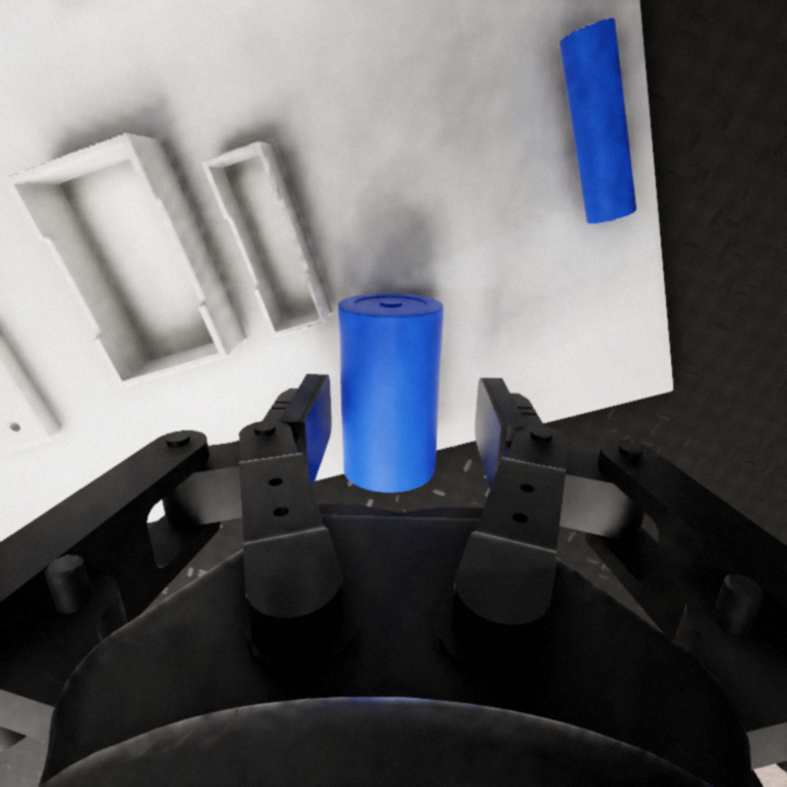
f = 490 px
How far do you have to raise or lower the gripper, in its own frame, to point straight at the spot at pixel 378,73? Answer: up 9.5cm
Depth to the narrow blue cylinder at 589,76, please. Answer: around 12.9cm
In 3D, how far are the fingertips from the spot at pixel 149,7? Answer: around 13.5cm
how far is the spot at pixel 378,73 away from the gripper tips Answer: around 9.9cm
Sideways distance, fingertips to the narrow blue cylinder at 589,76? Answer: right 4.8cm
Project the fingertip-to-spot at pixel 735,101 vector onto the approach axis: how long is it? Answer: around 3.2cm
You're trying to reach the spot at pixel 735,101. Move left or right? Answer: right
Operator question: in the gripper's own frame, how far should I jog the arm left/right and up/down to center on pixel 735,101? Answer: right 10.0cm, up 8.9cm
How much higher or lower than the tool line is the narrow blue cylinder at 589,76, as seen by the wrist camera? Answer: up 9.2cm
